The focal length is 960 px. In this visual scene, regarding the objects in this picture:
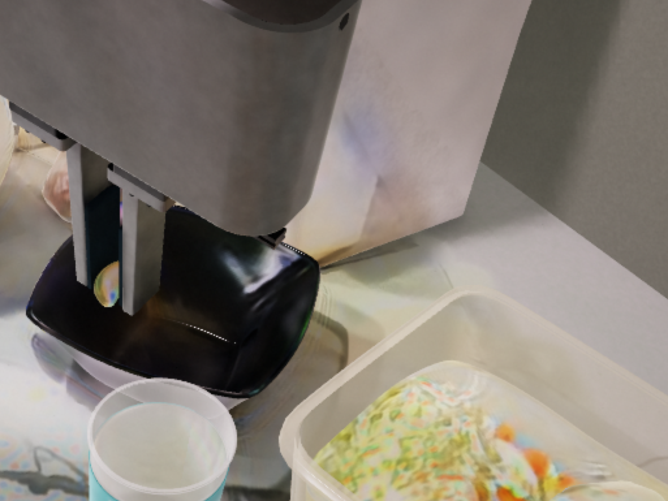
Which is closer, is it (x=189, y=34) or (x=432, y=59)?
(x=189, y=34)

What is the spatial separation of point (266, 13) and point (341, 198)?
1.263 ft

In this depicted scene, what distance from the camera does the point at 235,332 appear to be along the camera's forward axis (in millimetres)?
598

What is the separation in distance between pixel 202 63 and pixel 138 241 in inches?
4.93

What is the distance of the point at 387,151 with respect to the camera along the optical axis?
0.647 metres

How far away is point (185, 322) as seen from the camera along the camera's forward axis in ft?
1.979

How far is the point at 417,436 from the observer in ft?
1.583

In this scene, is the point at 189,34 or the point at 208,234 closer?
the point at 189,34

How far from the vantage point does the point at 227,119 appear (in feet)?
0.939

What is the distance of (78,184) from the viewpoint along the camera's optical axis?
37.9cm

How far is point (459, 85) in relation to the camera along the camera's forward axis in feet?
2.148

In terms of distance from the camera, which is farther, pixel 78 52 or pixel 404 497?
pixel 404 497

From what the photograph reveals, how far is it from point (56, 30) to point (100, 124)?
0.114 ft

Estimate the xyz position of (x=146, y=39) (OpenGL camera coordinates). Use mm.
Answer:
(-55, 62, -283)

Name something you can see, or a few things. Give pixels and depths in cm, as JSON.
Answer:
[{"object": "turquoise white cup", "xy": [145, 437], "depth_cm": 47.3}]

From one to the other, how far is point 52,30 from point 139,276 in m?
0.129

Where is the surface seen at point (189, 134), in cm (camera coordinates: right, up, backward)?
(-4.5, 3.6, -30.1)

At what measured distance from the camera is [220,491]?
437 mm
